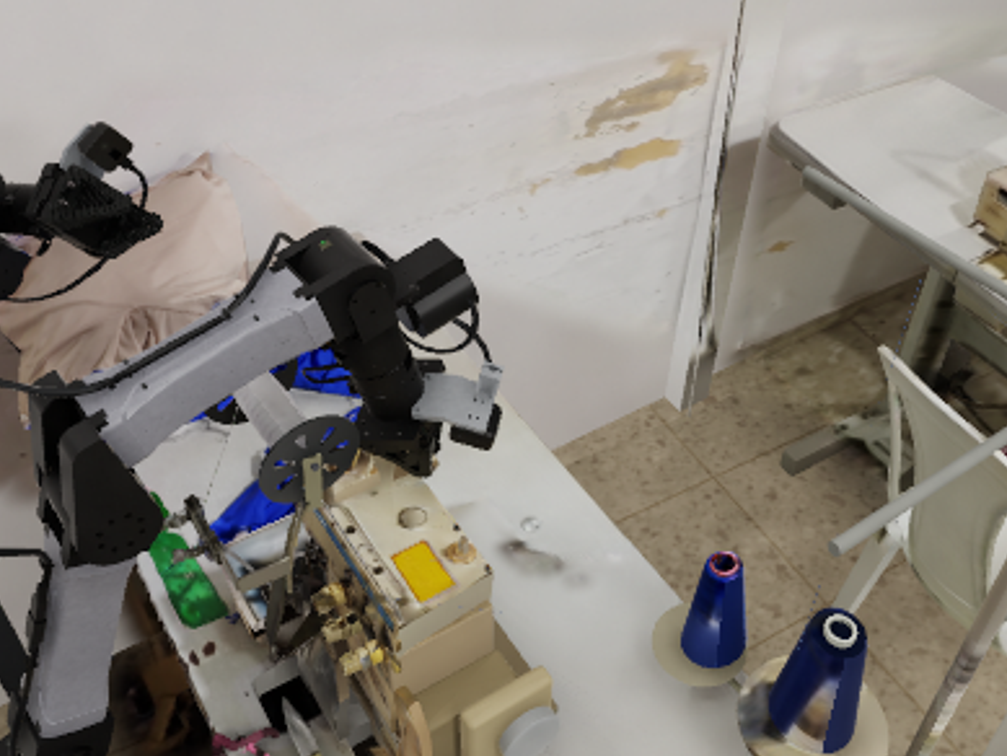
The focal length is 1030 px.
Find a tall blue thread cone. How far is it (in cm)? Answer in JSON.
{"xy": [824, 666], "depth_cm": 90.8}
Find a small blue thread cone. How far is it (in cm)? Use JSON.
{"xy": [718, 604], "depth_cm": 103.2}
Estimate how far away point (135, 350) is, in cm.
130.2
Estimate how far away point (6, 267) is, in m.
1.113
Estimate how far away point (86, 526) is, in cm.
75.3
